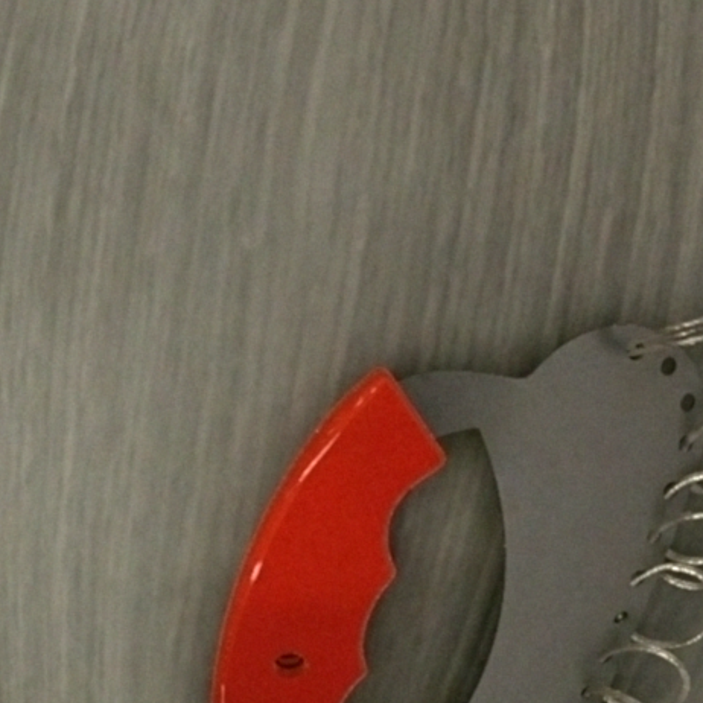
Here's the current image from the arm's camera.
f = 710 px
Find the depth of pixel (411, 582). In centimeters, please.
13.4 centimeters

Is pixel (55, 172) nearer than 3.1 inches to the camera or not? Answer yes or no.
no

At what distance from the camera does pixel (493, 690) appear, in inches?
5.4 inches

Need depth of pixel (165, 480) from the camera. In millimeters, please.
123 millimeters

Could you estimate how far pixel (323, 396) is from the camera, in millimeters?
124 millimeters

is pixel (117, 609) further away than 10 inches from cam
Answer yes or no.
no

